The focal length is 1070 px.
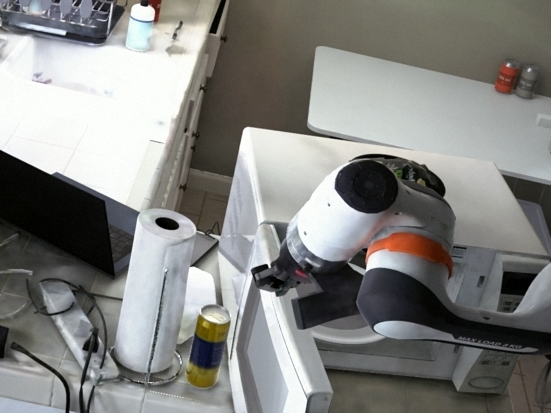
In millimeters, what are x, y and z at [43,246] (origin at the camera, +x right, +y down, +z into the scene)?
(-460, 80, 2117)

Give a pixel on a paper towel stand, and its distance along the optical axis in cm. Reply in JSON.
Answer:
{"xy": [150, 364], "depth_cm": 178.3}

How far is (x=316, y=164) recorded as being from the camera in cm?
198.4

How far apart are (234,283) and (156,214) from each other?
0.832 ft

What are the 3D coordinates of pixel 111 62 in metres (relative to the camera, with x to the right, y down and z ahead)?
(-0.476, -0.419, 3.089)

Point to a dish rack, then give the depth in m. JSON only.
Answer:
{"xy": [95, 26], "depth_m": 3.164}

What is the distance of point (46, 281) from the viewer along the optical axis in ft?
6.615

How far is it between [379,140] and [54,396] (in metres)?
1.839

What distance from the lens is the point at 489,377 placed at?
6.409 feet

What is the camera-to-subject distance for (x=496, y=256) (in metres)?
1.852

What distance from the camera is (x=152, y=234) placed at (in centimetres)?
170.6

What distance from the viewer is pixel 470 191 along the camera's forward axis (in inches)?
79.53

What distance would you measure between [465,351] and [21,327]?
800mm

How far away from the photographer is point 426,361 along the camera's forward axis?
6.432ft

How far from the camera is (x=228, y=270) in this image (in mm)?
2028

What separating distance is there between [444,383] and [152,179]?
851mm

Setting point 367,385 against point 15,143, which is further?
point 15,143

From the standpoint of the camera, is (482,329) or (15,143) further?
(15,143)

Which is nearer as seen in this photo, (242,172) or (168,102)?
(242,172)
